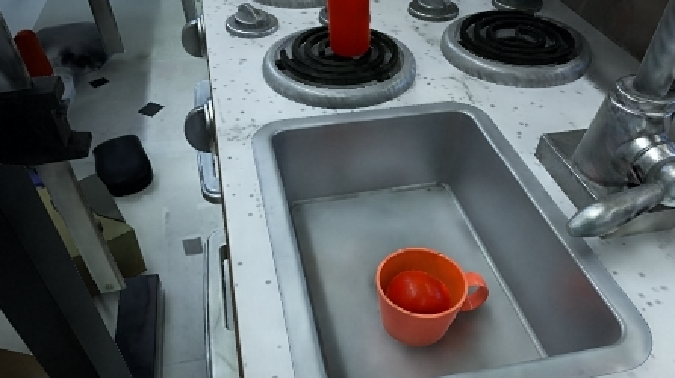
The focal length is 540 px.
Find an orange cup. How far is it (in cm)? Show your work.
Position in the image: (424, 259)
Edge pixels: (383, 322), (455, 263)
Size in the image = sqrt((455 - 383)^2 + (322 - 263)^2) = 93 px
Real size ≈ 6.1 cm
Distance = focal length * real size / size in the image = 540 * 6.1 / 93 = 35.4 cm
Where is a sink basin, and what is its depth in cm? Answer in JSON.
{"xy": [530, 269], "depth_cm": 35.7}
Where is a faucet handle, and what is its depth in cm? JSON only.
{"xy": [668, 173], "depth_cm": 29.3}
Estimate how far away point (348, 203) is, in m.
0.450
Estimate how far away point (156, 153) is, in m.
1.323
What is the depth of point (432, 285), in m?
0.338
